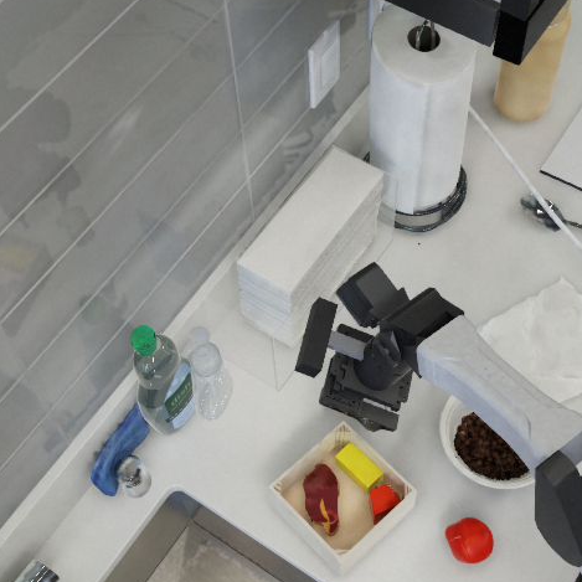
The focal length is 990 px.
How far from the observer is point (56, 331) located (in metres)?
1.08

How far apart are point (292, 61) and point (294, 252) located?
248 mm

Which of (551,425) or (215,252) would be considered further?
(215,252)

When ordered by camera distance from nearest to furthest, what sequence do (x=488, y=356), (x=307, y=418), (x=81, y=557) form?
(x=488, y=356), (x=81, y=557), (x=307, y=418)

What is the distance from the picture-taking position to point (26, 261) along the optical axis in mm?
972

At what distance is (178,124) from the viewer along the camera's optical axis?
109.6cm

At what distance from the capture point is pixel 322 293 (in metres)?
1.41

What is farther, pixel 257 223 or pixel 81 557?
pixel 257 223

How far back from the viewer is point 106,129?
0.98 m

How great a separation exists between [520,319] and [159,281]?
52.9cm

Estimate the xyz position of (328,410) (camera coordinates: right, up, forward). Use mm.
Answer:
(51, -163, 1367)

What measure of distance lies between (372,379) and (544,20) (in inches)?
18.43

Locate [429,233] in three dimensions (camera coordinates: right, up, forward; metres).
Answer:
(0.212, 0.087, 1.510)

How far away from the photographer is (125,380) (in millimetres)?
1289

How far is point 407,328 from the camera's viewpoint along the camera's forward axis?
1.03m

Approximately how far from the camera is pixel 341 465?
130.1 centimetres

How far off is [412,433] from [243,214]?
1.238 feet

